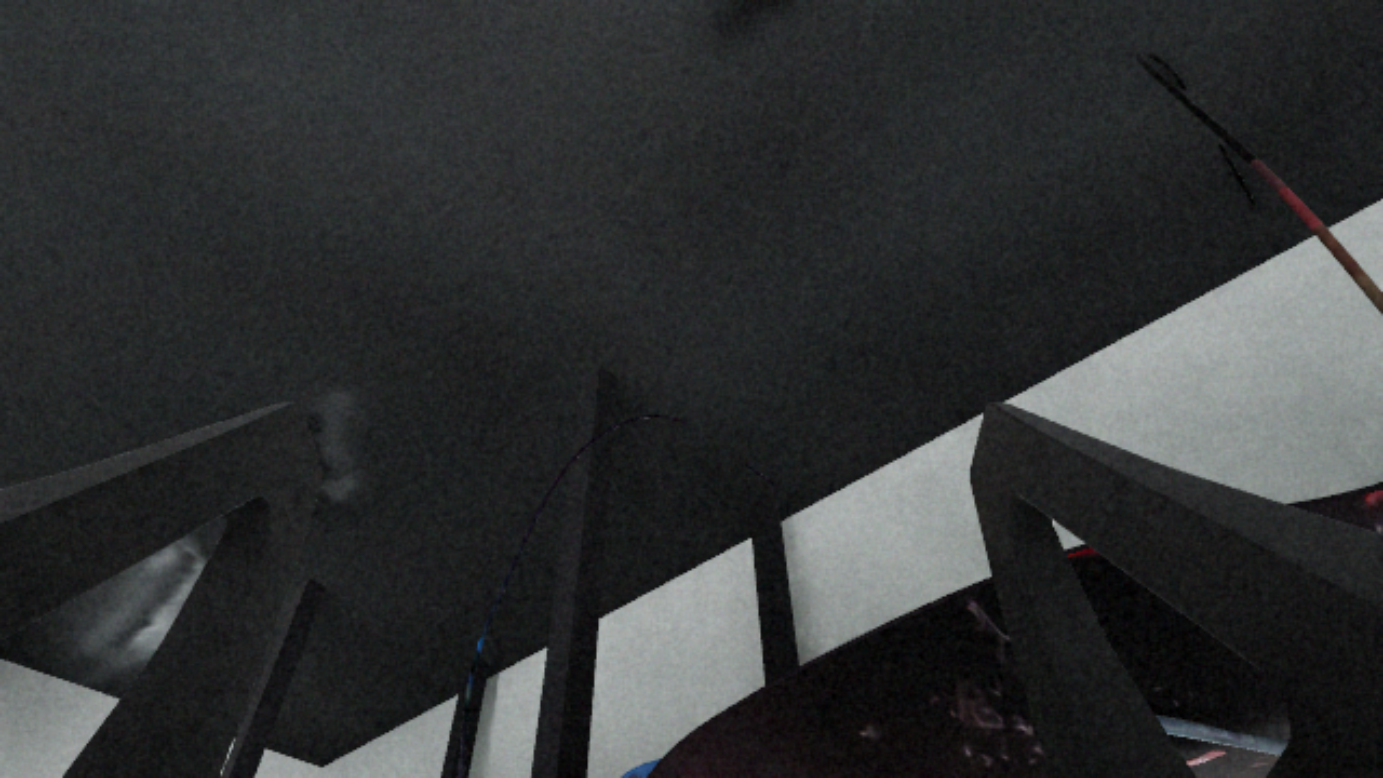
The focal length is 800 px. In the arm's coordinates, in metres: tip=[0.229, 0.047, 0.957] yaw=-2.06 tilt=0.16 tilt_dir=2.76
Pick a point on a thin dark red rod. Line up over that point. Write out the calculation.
Thin dark red rod: at (1306, 215)
Where the gripper would land: above the picture
Offset right in the picture ≈ 0.308 m
Offset up in the picture ≈ -0.109 m
Picture right, in the arm's axes = (cos(yaw), sin(yaw)) = (cos(-2.06), sin(-2.06)) = (-0.470, -0.883)
Picture up, in the arm's axes = (-sin(yaw), cos(yaw)) = (0.883, -0.470)
Move = offset right × picture right + offset up × picture up = 0.308 × (-0.470, -0.883) + (-0.109) × (0.883, -0.470) = (-0.241, -0.221) m
New position = tip + move = (0.229, 0.047) + (-0.241, -0.221) = (-0.012, -0.174) m
Distance to move = √((-0.241)² + (-0.221)²) = 0.327 m
Lined up before moving (within 0.02 m)? 0.327 ≥ 0.02, so no
